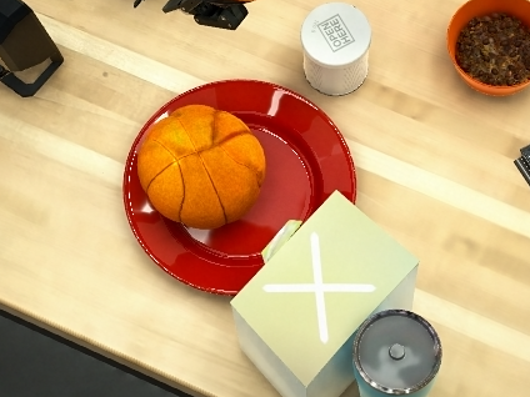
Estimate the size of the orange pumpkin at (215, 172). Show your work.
Physical size ≈ 13.7 cm
Endpoints: (142, 144), (259, 189)
Size in pixels = √((259 − 142)² + (189 − 144)²) = 125 px
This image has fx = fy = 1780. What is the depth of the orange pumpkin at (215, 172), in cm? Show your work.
Depth = focal length × physical size ÷ size in pixels = 1780 × 13.7 ÷ 125 = 195.1 cm
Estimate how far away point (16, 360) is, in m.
3.013
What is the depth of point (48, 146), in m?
2.051
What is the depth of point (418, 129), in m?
2.030
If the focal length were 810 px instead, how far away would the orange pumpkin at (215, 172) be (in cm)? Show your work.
Depth = focal length × physical size ÷ size in pixels = 810 × 13.7 ÷ 125 = 88.8 cm
